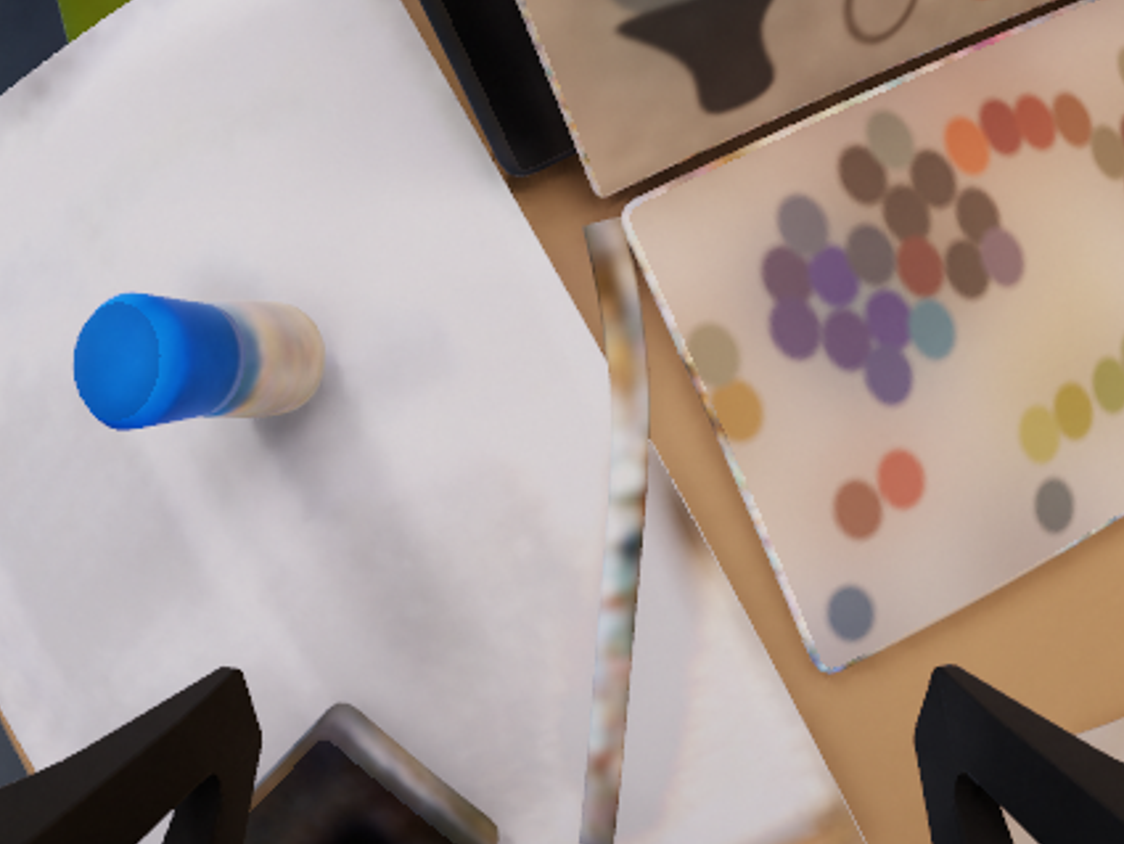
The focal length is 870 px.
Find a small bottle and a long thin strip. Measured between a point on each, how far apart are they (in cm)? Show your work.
Small bottle: at (297, 369), depth ≈ 18.5 cm
Long thin strip: at (622, 326), depth ≈ 20.5 cm
Gap across the image ≈ 7.3 cm
Depth gap = 20.5 − 18.5 = 2.0 cm
Straight-line distance = √(gap across the image² + depth gap²) = √(7.3² + 2.0²) = 7.6 cm
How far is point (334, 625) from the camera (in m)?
0.208
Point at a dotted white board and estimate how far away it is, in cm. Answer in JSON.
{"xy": [876, 384], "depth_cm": 20.2}
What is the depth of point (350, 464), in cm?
20.8
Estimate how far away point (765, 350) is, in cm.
20.2
